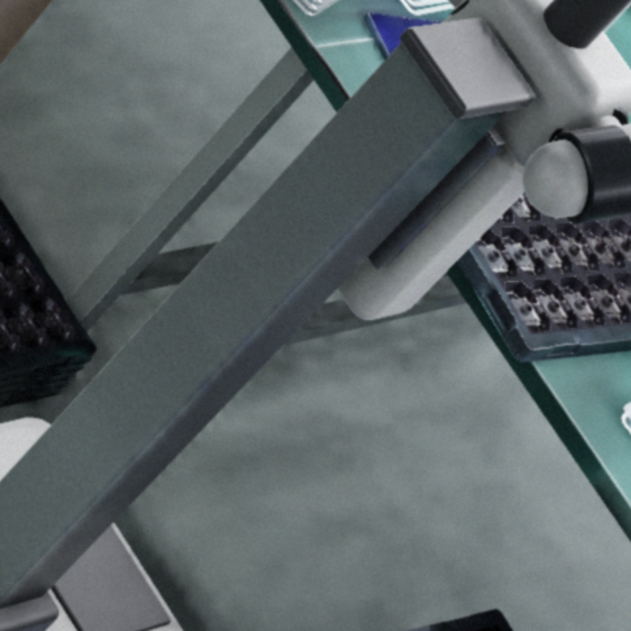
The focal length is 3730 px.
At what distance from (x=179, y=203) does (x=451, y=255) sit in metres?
0.930

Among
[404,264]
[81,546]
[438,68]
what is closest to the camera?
[438,68]

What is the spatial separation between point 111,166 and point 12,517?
127.5 cm

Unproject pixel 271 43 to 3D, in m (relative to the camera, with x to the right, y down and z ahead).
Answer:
(-0.070, -0.430, 5.898)

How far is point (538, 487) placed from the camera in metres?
5.590

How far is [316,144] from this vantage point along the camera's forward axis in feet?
12.795

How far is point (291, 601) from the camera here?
5095mm

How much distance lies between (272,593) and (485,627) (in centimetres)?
60.1

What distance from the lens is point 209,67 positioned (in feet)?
18.896

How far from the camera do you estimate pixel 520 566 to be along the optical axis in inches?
214.38

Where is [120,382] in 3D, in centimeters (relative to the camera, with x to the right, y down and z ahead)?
(-21.6, 7.4, 412.8)

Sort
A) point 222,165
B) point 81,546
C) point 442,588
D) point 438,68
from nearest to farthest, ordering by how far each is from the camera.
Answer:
point 438,68 → point 81,546 → point 222,165 → point 442,588

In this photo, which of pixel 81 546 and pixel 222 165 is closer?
pixel 81 546

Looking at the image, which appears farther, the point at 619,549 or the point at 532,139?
the point at 619,549

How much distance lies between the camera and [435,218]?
398.6 centimetres

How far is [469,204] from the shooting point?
3960mm

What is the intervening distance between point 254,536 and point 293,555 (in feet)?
0.214

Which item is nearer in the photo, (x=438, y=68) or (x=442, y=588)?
(x=438, y=68)

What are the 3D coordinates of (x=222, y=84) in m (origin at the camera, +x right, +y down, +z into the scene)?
(-0.143, -0.357, 5.752)

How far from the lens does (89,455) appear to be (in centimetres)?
417.5

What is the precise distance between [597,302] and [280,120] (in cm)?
131.9

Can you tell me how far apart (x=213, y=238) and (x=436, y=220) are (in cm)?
153.7

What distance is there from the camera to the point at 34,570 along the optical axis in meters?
4.280
